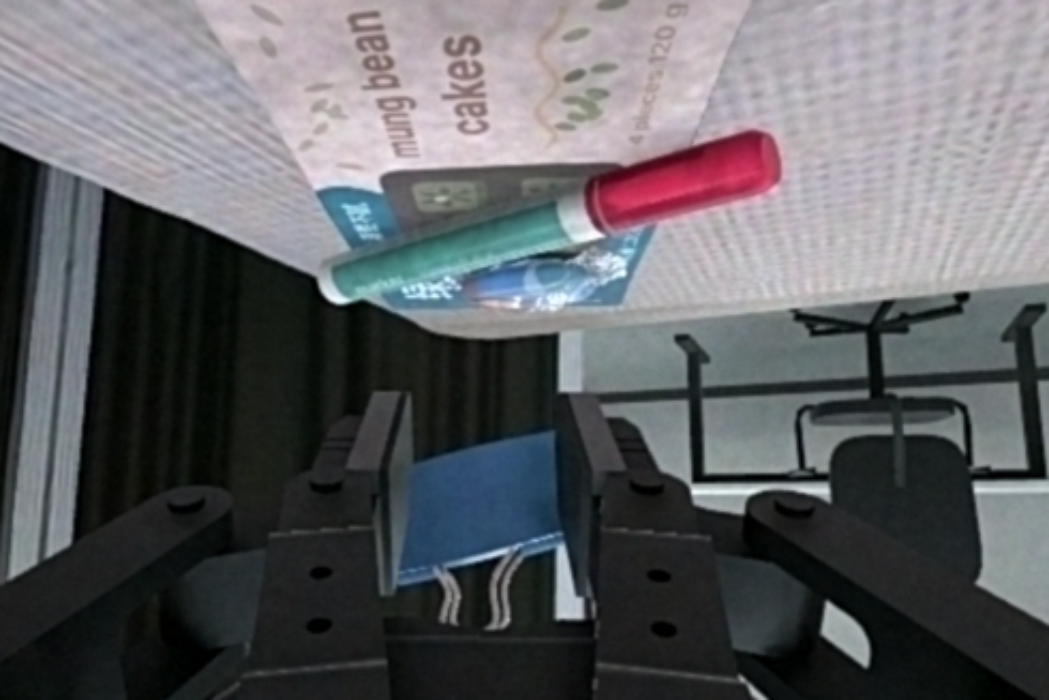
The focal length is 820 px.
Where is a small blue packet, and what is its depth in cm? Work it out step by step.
Position in the image: (538, 294)
Edge pixels: (466, 297), (624, 269)
Size in the image = √((624 - 466)² + (297 - 269)²) = 160 px
Physical size ≈ 5.4 cm
Distance = focal length · physical size / size in the image = 820 · 5.4 / 160 = 27.7 cm
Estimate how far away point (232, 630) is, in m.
0.11
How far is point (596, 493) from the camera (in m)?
0.12
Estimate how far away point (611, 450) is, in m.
0.13
